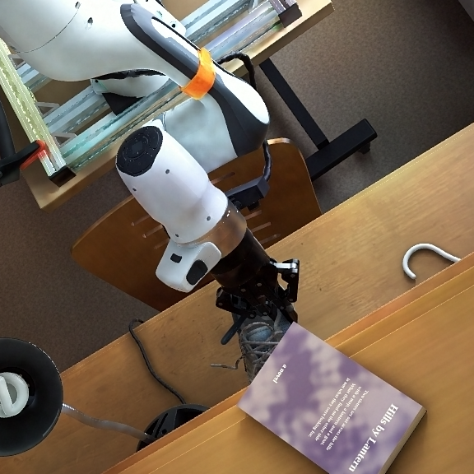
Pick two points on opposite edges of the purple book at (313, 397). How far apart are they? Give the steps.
Actual size ≈ 16.7 cm
Opposite edges: (263, 364), (398, 454)
Size in the image = sqrt((398 - 263)^2 + (454 - 364)^2) = 162 px
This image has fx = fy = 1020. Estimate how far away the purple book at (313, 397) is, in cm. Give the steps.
Depth = focal length * actual size / size in the image = 1020 * 16.7 / 162 = 105.1 cm
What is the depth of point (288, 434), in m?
1.029
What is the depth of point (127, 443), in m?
1.579
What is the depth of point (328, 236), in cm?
158.0
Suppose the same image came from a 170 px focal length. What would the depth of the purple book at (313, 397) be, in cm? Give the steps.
Depth = focal length * actual size / size in the image = 170 * 16.7 / 162 = 17.5 cm
